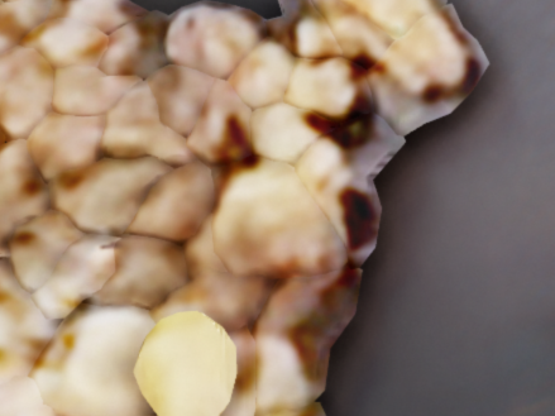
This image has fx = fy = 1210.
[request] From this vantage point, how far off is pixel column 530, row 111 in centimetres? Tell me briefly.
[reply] Around 34 centimetres.
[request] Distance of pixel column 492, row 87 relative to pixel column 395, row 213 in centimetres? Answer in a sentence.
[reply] It comes to 5 centimetres.
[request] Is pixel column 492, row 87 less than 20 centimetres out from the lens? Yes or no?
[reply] No
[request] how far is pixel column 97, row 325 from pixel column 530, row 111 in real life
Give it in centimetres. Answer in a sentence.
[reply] I'd say 13 centimetres.
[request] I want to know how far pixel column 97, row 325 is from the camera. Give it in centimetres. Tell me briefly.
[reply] Looks like 32 centimetres.
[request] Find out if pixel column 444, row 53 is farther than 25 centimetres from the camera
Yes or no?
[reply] Yes
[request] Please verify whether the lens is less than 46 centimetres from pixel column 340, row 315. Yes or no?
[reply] Yes
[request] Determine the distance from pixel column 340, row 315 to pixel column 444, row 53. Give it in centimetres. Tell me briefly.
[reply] Around 8 centimetres.
